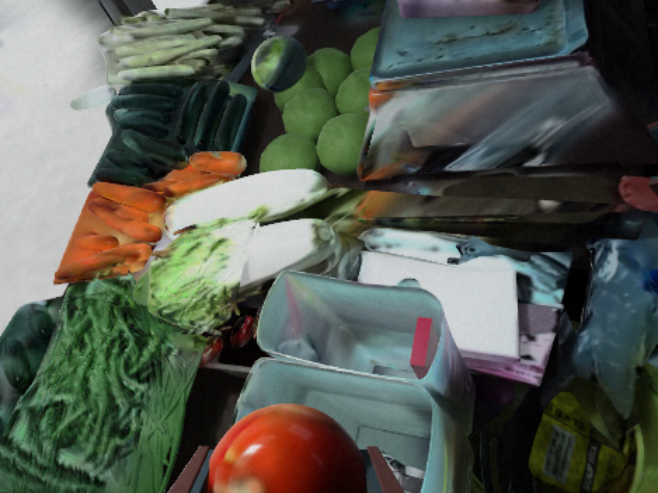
How far into the scene is the point at <401, 252>, counting from the camera?
A) 901 millimetres
B) 611 millimetres

B) 611 millimetres

How far into the scene is the weighing scale located at <423, 125>, counting from the camera?
A) 373 millimetres
B) 528 millimetres

B) 528 millimetres

How far into the scene is the translucent plastic bag located at <625, 329>, counting from the camera?
A) 860 millimetres
B) 1404 millimetres
C) 527 millimetres
D) 323 millimetres

C) 527 millimetres

How far into the scene is the red tomato located at <261, 479>, counting from the camera?
A) 243 millimetres
B) 143 millimetres
C) 412 millimetres
D) 84 millimetres

B) 143 millimetres

How far into the scene is the yellow sachet located at <578, 457>, counting from the camera?
A) 533 millimetres
B) 201 millimetres
C) 124 millimetres
D) 327 millimetres

A) 533 millimetres

How far into the scene is the point at <612, 142>, counting from the camera?
A) 501 millimetres
B) 1072 millimetres

A) 501 millimetres

What's the z-distance of the point at <458, 492> from the camera?
A) 394 millimetres
B) 675 millimetres

A) 394 millimetres

